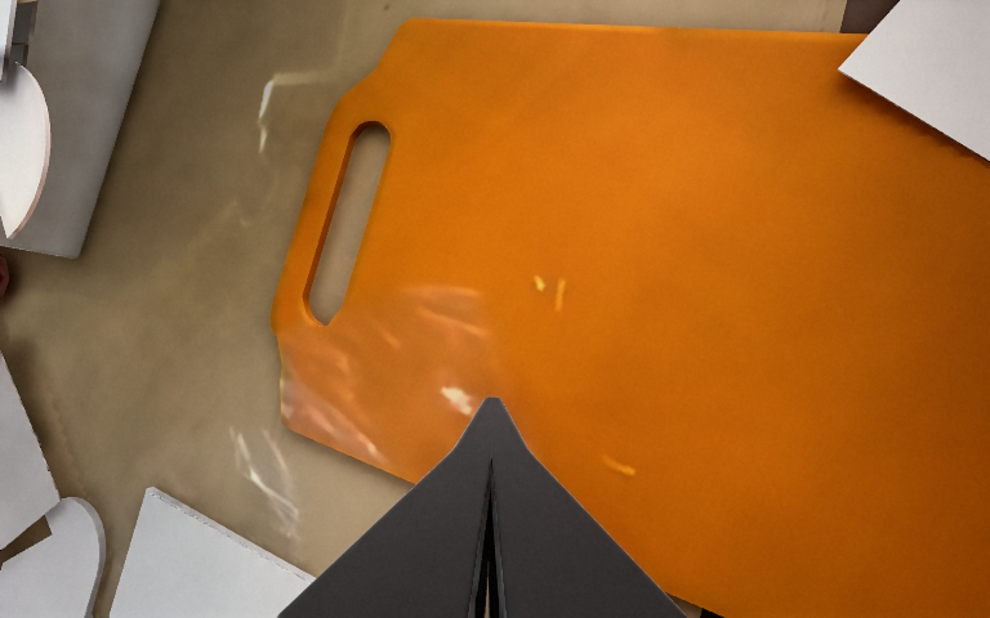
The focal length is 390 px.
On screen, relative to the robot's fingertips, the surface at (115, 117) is higher.
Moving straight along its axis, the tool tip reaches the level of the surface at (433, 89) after 8.3 cm.
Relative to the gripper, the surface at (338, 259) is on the left.
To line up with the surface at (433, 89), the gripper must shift left.
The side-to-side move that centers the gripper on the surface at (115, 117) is 19.0 cm left.
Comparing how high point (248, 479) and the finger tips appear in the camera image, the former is lower.
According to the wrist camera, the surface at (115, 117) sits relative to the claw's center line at 7.7 cm up.
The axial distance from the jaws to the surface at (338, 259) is 6.0 cm.
